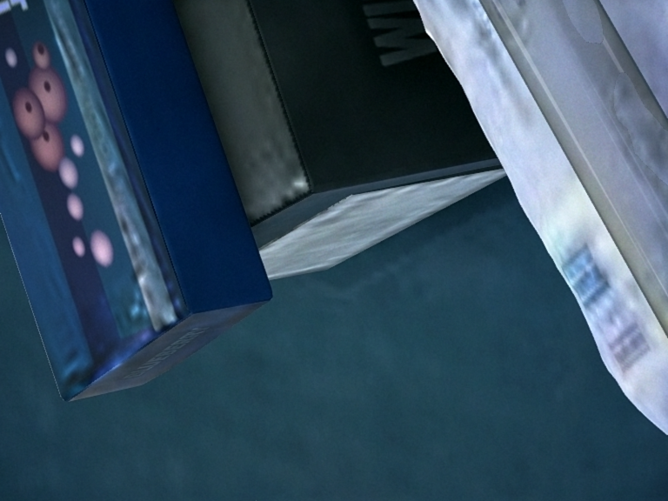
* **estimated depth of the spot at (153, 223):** 57.4 centimetres
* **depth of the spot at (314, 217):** 60.2 centimetres
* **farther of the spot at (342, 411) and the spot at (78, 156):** the spot at (342, 411)
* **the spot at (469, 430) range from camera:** 66.0 centimetres
